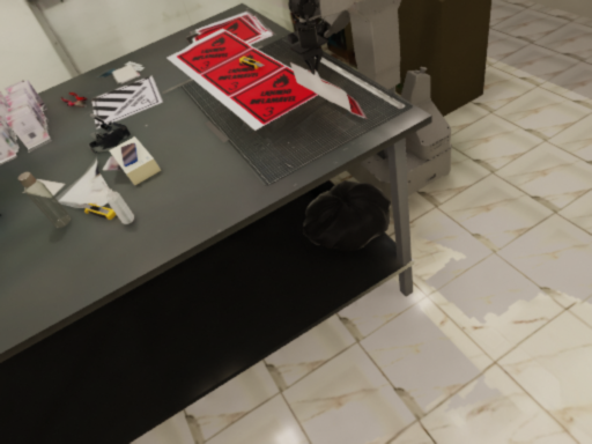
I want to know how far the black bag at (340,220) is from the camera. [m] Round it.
Looks like 2.1 meters.
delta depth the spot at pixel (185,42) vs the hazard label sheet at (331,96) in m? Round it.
Approximately 0.9 meters.
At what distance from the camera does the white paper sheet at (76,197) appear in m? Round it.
About 1.7 meters from the camera.
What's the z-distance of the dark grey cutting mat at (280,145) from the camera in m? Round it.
The camera is 1.6 meters from the dark grey cutting mat at (280,145).
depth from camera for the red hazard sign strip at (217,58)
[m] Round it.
Looks like 2.2 meters.
